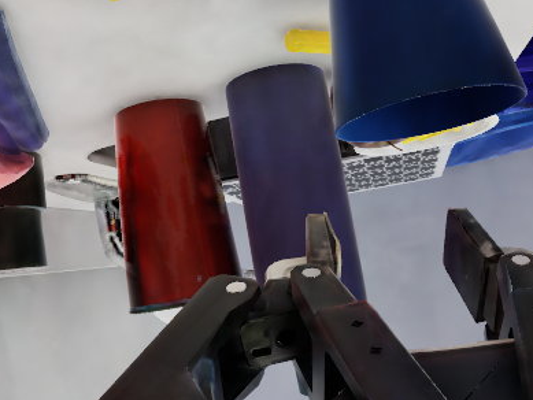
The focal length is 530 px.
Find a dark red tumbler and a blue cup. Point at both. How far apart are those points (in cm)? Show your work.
Dark red tumbler: at (166, 260), depth ~ 33.6 cm
Blue cup: at (381, 21), depth ~ 18.0 cm
Offset in the image plane ~ 16.2 cm
Depth offset = 33.6 - 18.0 = 15.6 cm
Total distance = sqrt(offset in the image plane**2 + depth offset**2) = sqrt(16.2**2 + 15.6**2) = 22.5 cm
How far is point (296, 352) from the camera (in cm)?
12.5
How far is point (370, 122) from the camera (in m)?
0.237
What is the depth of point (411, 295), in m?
1.599
